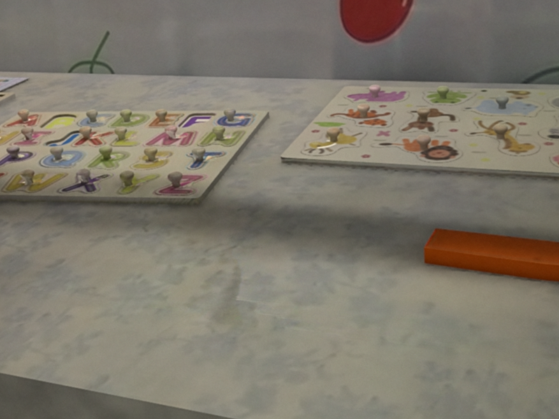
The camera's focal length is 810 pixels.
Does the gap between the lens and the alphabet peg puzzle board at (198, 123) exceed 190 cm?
No
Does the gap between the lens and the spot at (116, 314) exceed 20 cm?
Yes
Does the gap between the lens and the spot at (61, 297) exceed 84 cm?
No
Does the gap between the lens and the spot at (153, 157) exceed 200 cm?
No
